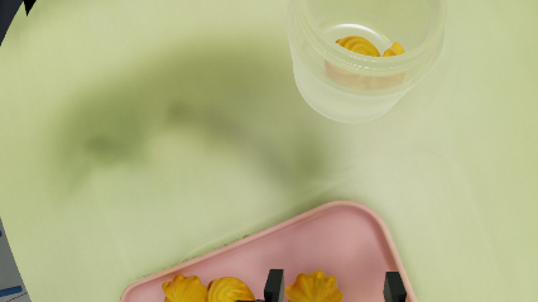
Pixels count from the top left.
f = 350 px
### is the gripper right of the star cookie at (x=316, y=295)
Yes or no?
Yes.

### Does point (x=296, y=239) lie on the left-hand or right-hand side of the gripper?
Left.

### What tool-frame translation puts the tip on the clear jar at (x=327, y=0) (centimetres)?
Left 0.5 cm / up 15.2 cm / forward 9.3 cm.

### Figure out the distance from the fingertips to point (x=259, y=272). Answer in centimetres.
9.7 cm.

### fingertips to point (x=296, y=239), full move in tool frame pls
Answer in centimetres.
Left 2.7 cm / down 1.9 cm / forward 7.7 cm.

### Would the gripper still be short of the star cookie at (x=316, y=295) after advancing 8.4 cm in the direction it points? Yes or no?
No.

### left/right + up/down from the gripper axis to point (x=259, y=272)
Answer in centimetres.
Left 5.4 cm / down 4.4 cm.

